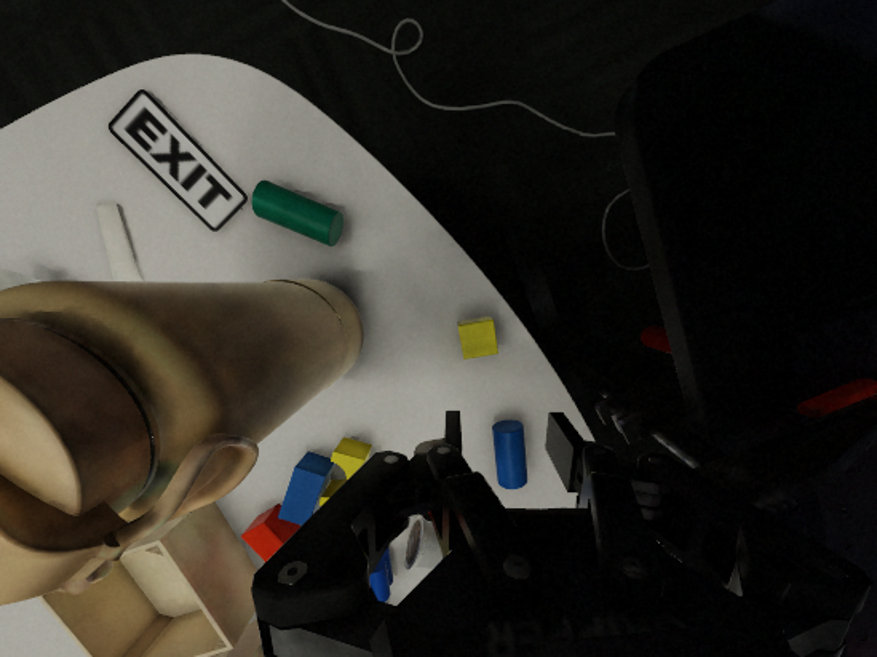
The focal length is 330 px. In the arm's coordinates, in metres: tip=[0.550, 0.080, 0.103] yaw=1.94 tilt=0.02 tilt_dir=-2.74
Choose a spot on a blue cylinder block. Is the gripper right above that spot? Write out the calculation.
Blue cylinder block: at (513, 437)
Going straight down, the gripper lands at: (480, 360)
Error right in the image ≈ 0.031 m
Error up in the image ≈ -0.066 m
Image right, in the arm's axes = (cos(yaw), sin(yaw)) = (cos(1.94), sin(1.94)) = (-0.361, 0.933)
Image up, in the arm's axes = (-sin(yaw), cos(yaw)) = (-0.933, -0.361)
Move = error right × image right + error up × image up = 0.031 × (-0.361, 0.933) + (-0.066) × (-0.933, -0.361) = (0.050, 0.053) m
Target = tip + move = (0.550, 0.080) + (0.050, 0.053) = (0.600, 0.133) m
Distance to move = √(0.050² + 0.053²) = 0.073 m
Lined up (within 0.02 m)? 0.073 ≥ 0.02, so no
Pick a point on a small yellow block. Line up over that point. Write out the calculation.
Small yellow block: at (472, 342)
Going straight down, the gripper lands at: (480, 360)
Error right in the image ≈ -0.010 m
Error up in the image ≈ 0.022 m
Image right, in the arm's axes = (cos(yaw), sin(yaw)) = (cos(1.94), sin(1.94)) = (-0.361, 0.933)
Image up, in the arm's axes = (-sin(yaw), cos(yaw)) = (-0.933, -0.361)
Move = error right × image right + error up × image up = -0.010 × (-0.361, 0.933) + 0.022 × (-0.933, -0.361) = (-0.017, -0.017) m
Target = tip + move = (0.550, 0.080) + (-0.017, -0.017) = (0.533, 0.063) m
Distance to move = √((-0.017)² + (-0.017)²) = 0.024 m
Lined up already (within 0.02 m)? 0.024 ≥ 0.02, so no
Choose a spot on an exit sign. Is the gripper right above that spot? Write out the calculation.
Exit sign: at (171, 143)
Going straight down, the gripper lands at: (480, 360)
Error right in the image ≈ -0.249 m
Error up in the image ≈ 0.170 m
Image right, in the arm's axes = (cos(yaw), sin(yaw)) = (cos(1.94), sin(1.94)) = (-0.361, 0.933)
Image up, in the arm's axes = (-sin(yaw), cos(yaw)) = (-0.933, -0.361)
Move = error right × image right + error up × image up = -0.249 × (-0.361, 0.933) + 0.170 × (-0.933, -0.361) = (-0.069, -0.294) m
Target = tip + move = (0.550, 0.080) + (-0.069, -0.294) = (0.481, -0.214) m
Distance to move = √((-0.069)² + (-0.294)²) = 0.302 m
Lined up (within 0.02 m)? 0.302 ≥ 0.02, so no
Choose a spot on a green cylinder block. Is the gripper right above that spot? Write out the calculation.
Green cylinder block: at (317, 216)
Going straight down, the gripper lands at: (480, 360)
Error right in the image ≈ -0.132 m
Error up in the image ≈ 0.116 m
Image right, in the arm's axes = (cos(yaw), sin(yaw)) = (cos(1.94), sin(1.94)) = (-0.361, 0.933)
Image up, in the arm's axes = (-sin(yaw), cos(yaw)) = (-0.933, -0.361)
Move = error right × image right + error up × image up = -0.132 × (-0.361, 0.933) + 0.116 × (-0.933, -0.361) = (-0.061, -0.165) m
Target = tip + move = (0.550, 0.080) + (-0.061, -0.165) = (0.489, -0.085) m
Distance to move = √((-0.061)² + (-0.165)²) = 0.176 m
Lined up (within 0.02 m)? 0.176 ≥ 0.02, so no
